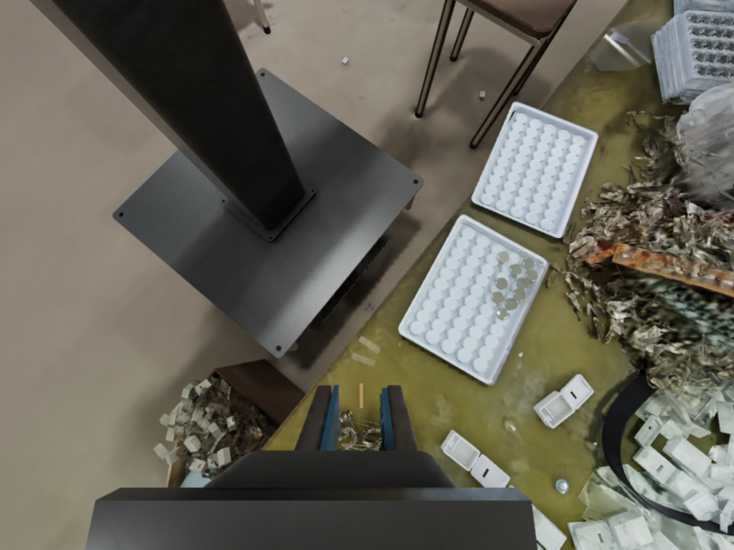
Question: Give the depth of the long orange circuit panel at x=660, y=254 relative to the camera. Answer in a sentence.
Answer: The range from the camera to the long orange circuit panel at x=660, y=254 is 0.251 m.

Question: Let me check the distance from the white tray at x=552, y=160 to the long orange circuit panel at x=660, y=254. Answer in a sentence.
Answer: The long orange circuit panel at x=660, y=254 lies at a distance from the white tray at x=552, y=160 of about 0.133 m.

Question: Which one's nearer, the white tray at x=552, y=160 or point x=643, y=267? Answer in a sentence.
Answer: In the depth comparison of the white tray at x=552, y=160 and point x=643, y=267, the closer one is point x=643, y=267.

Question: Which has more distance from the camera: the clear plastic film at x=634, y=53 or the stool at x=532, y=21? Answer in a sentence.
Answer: In terms of distance to the camera, between the stool at x=532, y=21 and the clear plastic film at x=634, y=53 the larger belongs to the stool.

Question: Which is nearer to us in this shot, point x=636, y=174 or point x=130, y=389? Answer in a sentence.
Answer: Between point x=636, y=174 and point x=130, y=389, the one that comes first in depth is point x=636, y=174.

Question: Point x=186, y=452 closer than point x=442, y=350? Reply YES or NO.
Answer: NO

